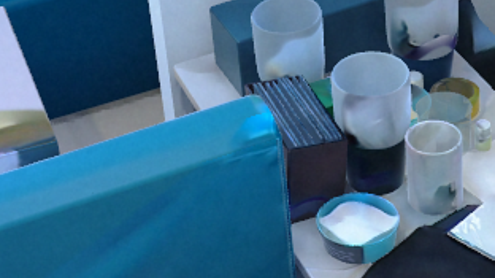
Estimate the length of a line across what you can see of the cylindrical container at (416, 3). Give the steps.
Physical size ≈ 14.3 cm
Edge pixels: (385, 25), (458, 25)
Size in pixels = 458 − 385 = 73 px
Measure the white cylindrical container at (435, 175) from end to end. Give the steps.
Physical size ≈ 17.4 cm
Edge pixels: (433, 121), (433, 216)
Size in pixels = 216 − 121 = 95 px
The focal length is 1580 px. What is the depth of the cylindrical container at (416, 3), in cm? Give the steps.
Distance = focal length × physical size ÷ size in pixels = 1580 × 14.3 ÷ 73 = 309.5 cm
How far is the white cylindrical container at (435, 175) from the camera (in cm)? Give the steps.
Distance = focal length × physical size ÷ size in pixels = 1580 × 17.4 ÷ 95 = 289.4 cm
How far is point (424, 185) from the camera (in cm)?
289.1
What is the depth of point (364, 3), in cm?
327.9
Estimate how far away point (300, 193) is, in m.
2.929
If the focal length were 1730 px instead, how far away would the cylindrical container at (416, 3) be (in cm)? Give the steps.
Distance = focal length × physical size ÷ size in pixels = 1730 × 14.3 ÷ 73 = 338.9 cm
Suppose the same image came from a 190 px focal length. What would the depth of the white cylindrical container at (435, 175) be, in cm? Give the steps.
Distance = focal length × physical size ÷ size in pixels = 190 × 17.4 ÷ 95 = 34.8 cm
